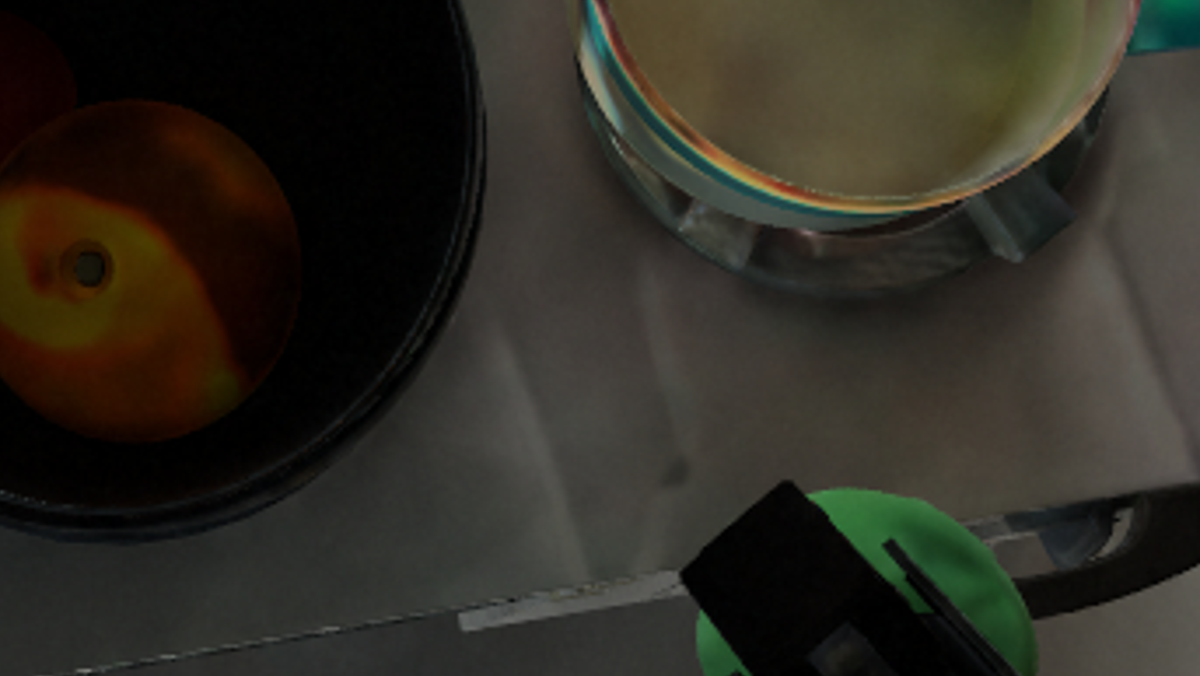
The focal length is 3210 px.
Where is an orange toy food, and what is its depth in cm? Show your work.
Pixel: (89, 271)
Opposite edges: (132, 98), (132, 441)
Span in pixels = 441 - 98 = 343 px
True span ≈ 7.7 cm
Distance from the camera = focal length · true span / span in pixels = 3210 · 7.7 / 343 = 72.1 cm
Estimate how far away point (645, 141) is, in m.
0.73
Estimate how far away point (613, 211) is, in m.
0.78
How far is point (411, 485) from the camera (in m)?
0.77
